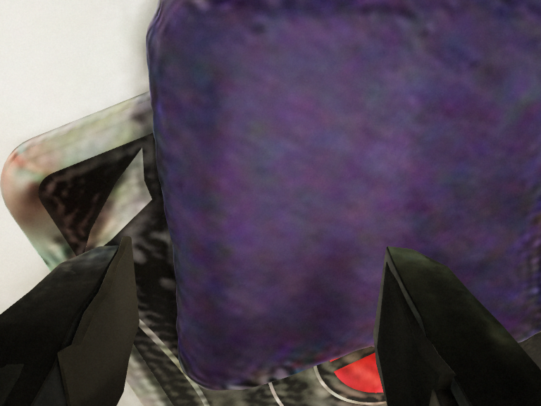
Depth of pixel (238, 182) from the viewer? A rough figure will do. Say it as you would aloud.
Answer: Twelve centimetres
how far pixel (420, 333) from pixel (369, 390)
A rough figure will do. Say it as you would aloud.
Answer: Eleven centimetres
Pixel (342, 329) closer than 21 centimetres to the lens?
Answer: Yes
Please compute the straight-line distance between pixel (283, 17) and pixel (342, 329). A rough figure will do. Say it as you would aloud.
Answer: Eight centimetres
